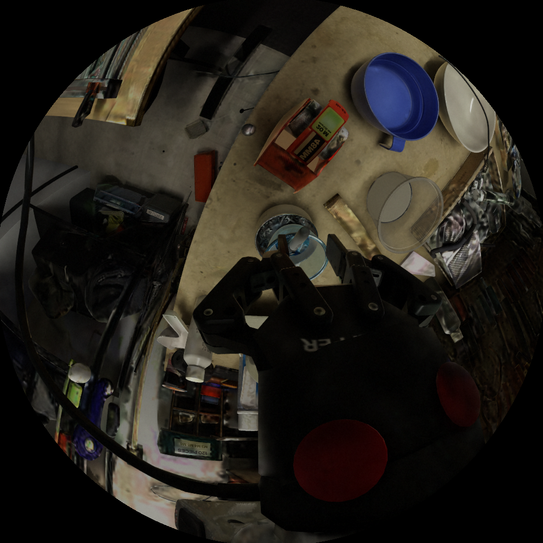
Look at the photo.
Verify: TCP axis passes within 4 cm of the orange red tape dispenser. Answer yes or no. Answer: No.
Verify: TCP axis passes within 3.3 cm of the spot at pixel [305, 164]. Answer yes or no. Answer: No.
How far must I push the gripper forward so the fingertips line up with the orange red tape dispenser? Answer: Roughly 5.4 cm.
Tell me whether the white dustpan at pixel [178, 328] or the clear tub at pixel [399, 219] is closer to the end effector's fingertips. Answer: The clear tub.
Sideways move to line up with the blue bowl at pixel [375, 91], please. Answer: 9.5 cm right.
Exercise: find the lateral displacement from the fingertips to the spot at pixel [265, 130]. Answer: 3.6 cm left.
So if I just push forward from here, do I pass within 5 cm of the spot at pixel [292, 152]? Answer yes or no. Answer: No.
